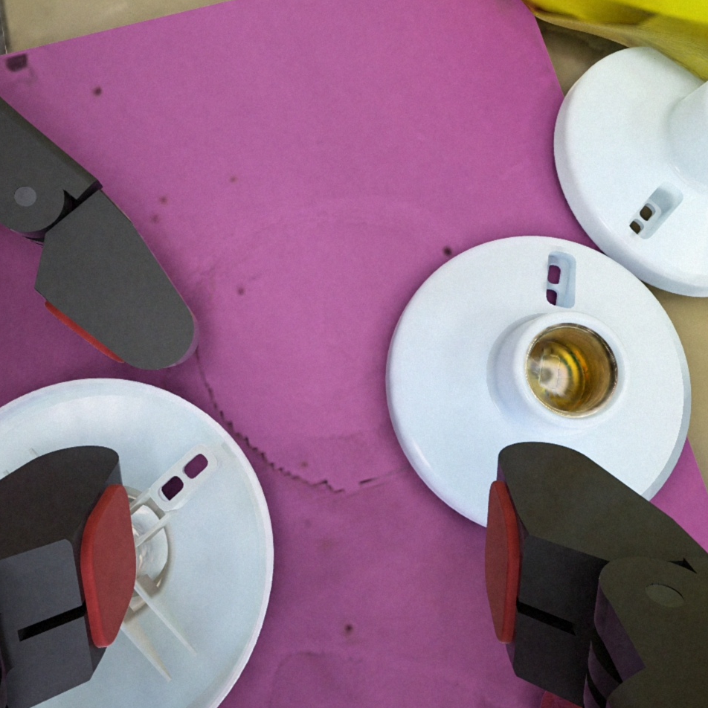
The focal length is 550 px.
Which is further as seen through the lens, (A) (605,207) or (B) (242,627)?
(A) (605,207)

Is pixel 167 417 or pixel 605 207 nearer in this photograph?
pixel 167 417

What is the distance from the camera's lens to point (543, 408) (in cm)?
17.4

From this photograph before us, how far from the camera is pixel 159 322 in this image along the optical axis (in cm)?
17.0

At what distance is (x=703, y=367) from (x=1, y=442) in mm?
271

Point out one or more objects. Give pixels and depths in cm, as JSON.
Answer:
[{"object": "white lamp holder", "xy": [475, 375], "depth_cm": 19.6}]

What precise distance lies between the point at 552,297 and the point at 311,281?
0.318 feet

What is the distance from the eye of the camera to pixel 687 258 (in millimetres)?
214

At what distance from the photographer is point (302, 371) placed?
21.5 cm

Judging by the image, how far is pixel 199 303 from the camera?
22.0 centimetres

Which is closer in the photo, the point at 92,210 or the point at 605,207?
the point at 92,210

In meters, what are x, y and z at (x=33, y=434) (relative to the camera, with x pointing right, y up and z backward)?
(-0.106, -0.027, -0.182)

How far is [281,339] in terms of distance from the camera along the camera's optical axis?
0.712 feet

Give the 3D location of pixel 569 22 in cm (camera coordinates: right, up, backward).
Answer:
(9.7, 14.9, -24.6)

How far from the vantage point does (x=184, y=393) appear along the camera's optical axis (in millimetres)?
214

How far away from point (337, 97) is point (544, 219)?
10.2 cm

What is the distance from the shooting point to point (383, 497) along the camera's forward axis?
8.16 inches

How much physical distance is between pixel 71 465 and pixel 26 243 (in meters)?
0.121
